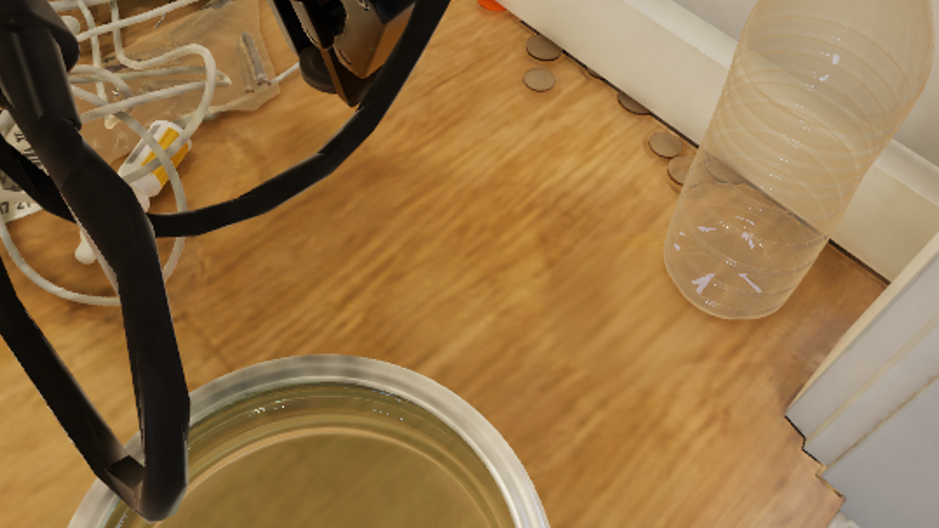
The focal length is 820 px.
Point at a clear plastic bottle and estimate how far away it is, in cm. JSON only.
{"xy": [845, 13], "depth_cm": 25.2}
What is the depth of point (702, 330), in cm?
37.0
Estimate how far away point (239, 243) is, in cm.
37.5
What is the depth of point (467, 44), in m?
0.473
